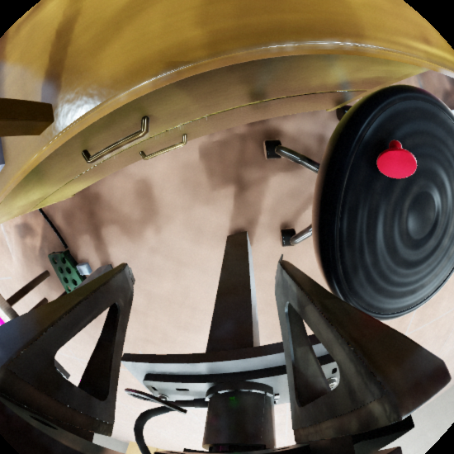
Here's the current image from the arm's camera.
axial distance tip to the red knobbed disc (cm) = 7.6
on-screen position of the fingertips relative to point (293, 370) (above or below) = above
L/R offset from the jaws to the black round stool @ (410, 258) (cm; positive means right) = 26.1
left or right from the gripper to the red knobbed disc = right
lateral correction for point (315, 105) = right
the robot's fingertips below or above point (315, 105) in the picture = below
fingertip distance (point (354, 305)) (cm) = 21.7
